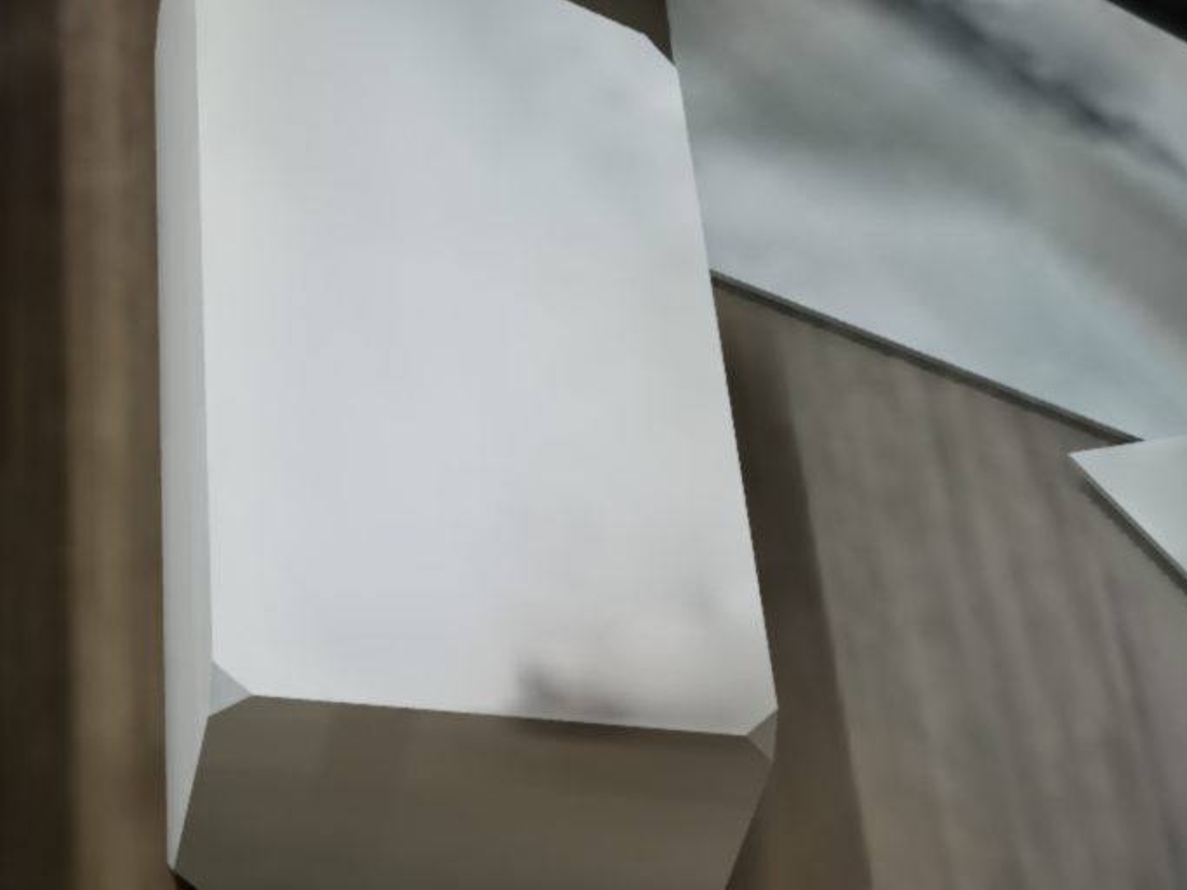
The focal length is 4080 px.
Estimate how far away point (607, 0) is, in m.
0.559
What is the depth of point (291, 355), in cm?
45.0
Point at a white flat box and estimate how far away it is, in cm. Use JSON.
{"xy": [565, 590], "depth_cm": 43.5}
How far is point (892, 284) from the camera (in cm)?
52.9
